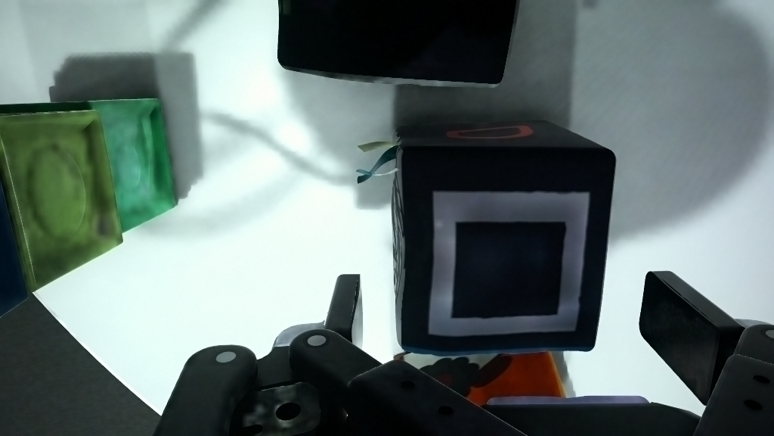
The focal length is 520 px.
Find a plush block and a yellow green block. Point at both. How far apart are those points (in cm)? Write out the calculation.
Plush block: at (517, 225), depth ≈ 17.9 cm
Yellow green block: at (63, 210), depth ≈ 17.7 cm
Gap in the image plane ≈ 15.6 cm
Depth gap = 17.9 - 17.7 = 0.2 cm
Total distance = √(gap in the image plane² + depth gap²) = √(15.6² + 0.2²) = 15.6 cm
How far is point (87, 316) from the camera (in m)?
0.28
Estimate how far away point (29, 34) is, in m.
0.24
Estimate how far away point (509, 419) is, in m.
0.09
